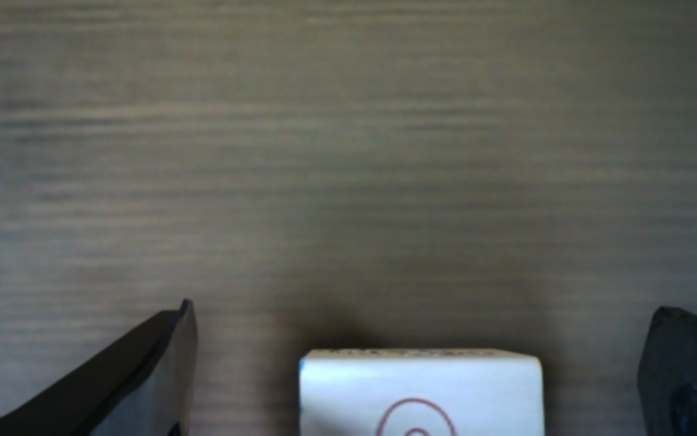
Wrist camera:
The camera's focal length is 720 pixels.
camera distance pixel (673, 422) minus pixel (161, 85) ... -3.5 cm
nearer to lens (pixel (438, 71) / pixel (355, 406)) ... pixel (355, 406)
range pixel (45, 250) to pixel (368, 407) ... 6.5 cm
